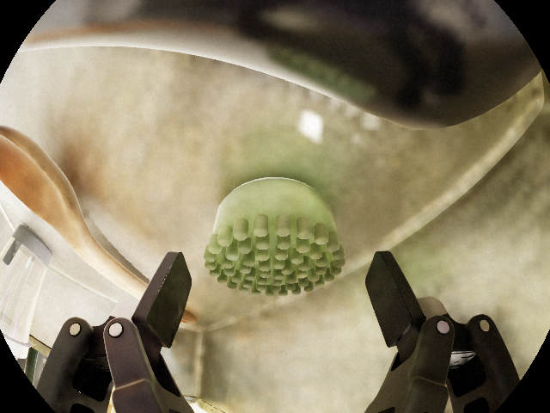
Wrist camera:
Camera distance of point (460, 138) (cm)?
Answer:
6.9 cm.
How much farther from the camera is point (247, 349) than the green scrub brush located at (297, 239) (cm)?
Answer:
11.8 cm.
am i right that point (351, 13) is further from camera than point (205, 102)
Answer:
No.
Next: depth of point (278, 381) minus depth of point (412, 163). I need it in cm.
Answer:
5.5 cm.
Need depth of the wooden spoon located at (51, 204) from the camera. I need it in cm.
Answer:
8.0 cm.
If you stretched a string from the green scrub brush located at (297, 239) straight to the wooden spoon located at (51, 204), how long would it be (cm)?
Answer:
15.9 cm.
Tell me how far it is between point (205, 102) and point (351, 13). I need it in cm.
Answer:
6.5 cm.
What distance separates point (278, 381) from point (460, 138) (cm)?
Answer:
21.6 cm.
